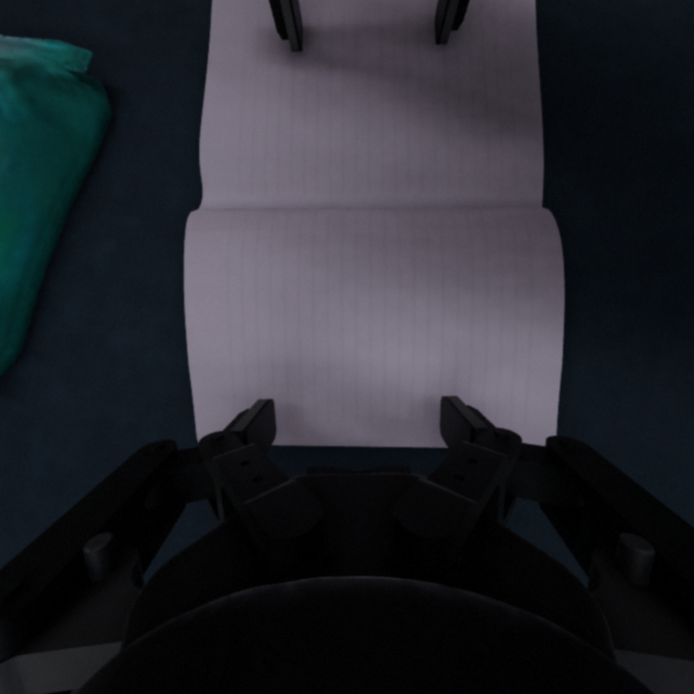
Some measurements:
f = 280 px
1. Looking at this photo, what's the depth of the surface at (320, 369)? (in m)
Looks like 0.161 m.
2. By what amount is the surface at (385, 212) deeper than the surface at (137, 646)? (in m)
It's 0.141 m deeper.
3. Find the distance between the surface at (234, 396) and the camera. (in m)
Estimated at 0.166 m.
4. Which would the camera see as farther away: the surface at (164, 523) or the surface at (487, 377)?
Probably the surface at (487, 377).
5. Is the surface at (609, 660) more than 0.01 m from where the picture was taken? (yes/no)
Yes.
